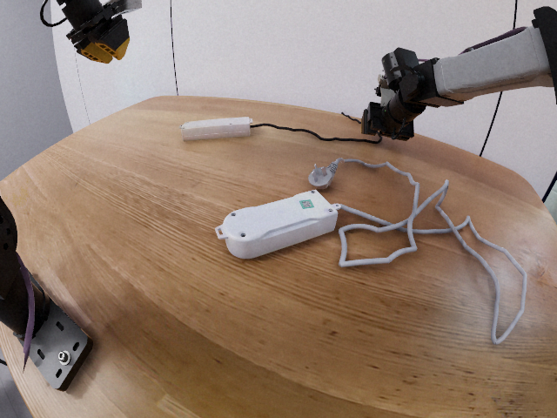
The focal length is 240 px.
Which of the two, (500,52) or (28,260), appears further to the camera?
(28,260)

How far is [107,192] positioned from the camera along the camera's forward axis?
35.2 cm

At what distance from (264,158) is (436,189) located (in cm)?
33.0

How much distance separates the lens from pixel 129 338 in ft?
0.574

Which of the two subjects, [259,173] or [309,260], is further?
[259,173]

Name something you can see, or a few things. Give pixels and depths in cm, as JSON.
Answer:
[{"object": "white power strip", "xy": [243, 232], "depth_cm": 24.5}, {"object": "white cord", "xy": [323, 178], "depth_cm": 34.8}]

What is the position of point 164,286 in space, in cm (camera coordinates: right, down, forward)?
(-11.9, 8.1, 22.5)

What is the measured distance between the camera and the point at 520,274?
0.222m

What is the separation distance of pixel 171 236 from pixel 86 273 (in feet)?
0.407

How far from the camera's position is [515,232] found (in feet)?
0.952

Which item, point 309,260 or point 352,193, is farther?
point 352,193

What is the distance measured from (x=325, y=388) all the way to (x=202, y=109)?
77.9cm

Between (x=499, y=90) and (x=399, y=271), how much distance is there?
257 millimetres

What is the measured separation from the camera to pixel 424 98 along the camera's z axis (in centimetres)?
28.1

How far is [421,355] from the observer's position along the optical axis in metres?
0.168

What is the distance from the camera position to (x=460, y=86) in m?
0.217

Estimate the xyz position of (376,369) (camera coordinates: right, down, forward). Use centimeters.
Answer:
(8.4, 13.8, 16.4)

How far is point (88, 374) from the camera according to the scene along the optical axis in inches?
5.35
